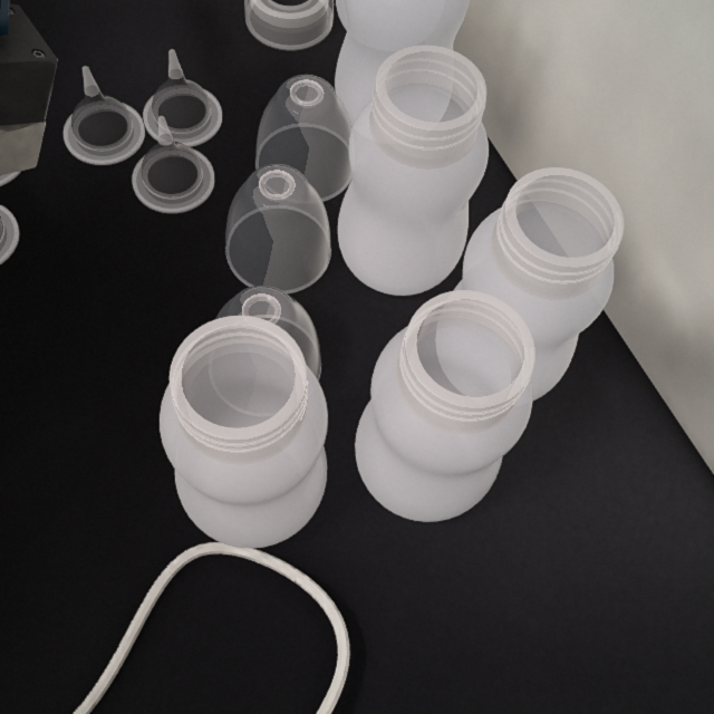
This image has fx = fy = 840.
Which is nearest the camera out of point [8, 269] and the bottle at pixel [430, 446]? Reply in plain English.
That would be the bottle at pixel [430, 446].
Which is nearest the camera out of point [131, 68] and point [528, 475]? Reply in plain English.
That would be point [528, 475].
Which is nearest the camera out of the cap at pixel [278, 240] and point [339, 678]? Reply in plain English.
That would be point [339, 678].
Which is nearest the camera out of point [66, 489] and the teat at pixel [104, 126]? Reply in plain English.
That would be point [66, 489].
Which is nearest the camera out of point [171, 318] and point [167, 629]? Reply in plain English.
That would be point [167, 629].
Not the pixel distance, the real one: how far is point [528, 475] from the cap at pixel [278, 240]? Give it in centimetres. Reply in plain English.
That's roughly 13.3 cm.
